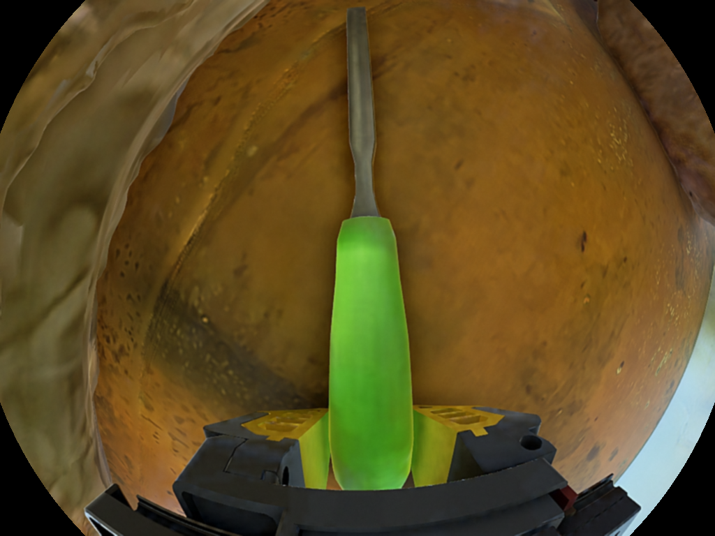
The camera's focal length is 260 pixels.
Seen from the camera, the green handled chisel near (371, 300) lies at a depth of 3 inches.
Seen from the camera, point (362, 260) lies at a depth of 3 inches.
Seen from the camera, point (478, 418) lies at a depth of 3 inches.
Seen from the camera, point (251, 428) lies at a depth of 2 inches.
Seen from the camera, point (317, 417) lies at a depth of 3 inches.
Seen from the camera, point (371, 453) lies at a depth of 3 inches.
